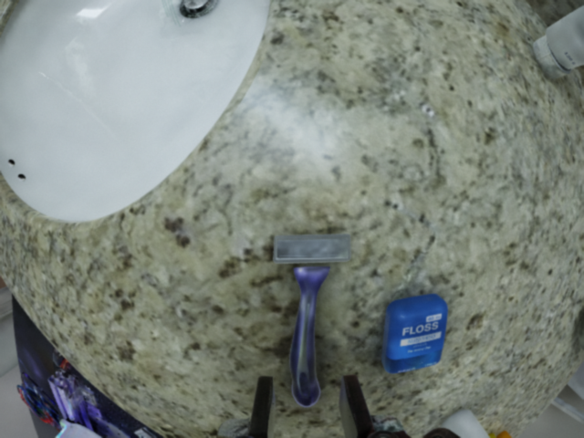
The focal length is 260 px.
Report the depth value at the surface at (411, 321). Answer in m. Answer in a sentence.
The surface at (411, 321) lies at roughly 0.134 m from the camera.
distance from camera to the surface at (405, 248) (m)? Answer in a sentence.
As far as I can tell, the surface at (405, 248) is 0.146 m from the camera.
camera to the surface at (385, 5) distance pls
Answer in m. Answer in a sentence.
The distance between the lens and the surface at (385, 5) is 0.124 m.
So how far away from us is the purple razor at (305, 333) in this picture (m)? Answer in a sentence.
Along the camera's viewing axis, the purple razor at (305, 333) is 0.128 m out.
